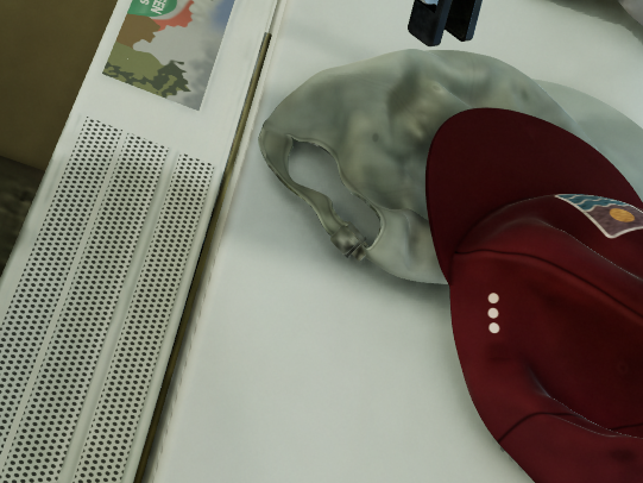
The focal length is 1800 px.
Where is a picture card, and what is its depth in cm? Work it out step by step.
Position in the image: (194, 7)
Opposite edges: (129, 5), (221, 41)
Size in the image = sqrt((221 - 129)**2 + (41 - 5)**2) = 99 px
Real size ~ 7.7 cm
Depth = focal length * real size / size in the image = 1800 * 7.7 / 99 = 140.0 cm
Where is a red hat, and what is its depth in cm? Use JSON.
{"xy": [562, 307], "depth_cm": 96.0}
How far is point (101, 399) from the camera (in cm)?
109.8
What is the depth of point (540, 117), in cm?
114.2
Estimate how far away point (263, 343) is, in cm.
94.0
